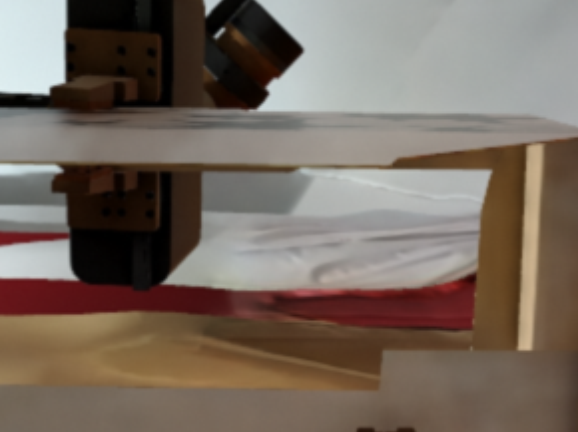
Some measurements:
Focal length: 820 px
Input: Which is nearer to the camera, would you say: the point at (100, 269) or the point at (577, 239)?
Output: the point at (577, 239)
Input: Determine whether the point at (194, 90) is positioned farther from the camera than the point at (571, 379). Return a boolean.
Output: true
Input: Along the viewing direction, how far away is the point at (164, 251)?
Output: 14.7 in
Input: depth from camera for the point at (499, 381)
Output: 8.8 in
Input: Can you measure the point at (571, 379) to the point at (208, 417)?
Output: 4.1 in
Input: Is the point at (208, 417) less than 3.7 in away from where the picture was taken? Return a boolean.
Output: false
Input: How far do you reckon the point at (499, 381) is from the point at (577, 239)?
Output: 1.9 in
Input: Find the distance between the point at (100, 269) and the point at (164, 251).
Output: 1.2 in
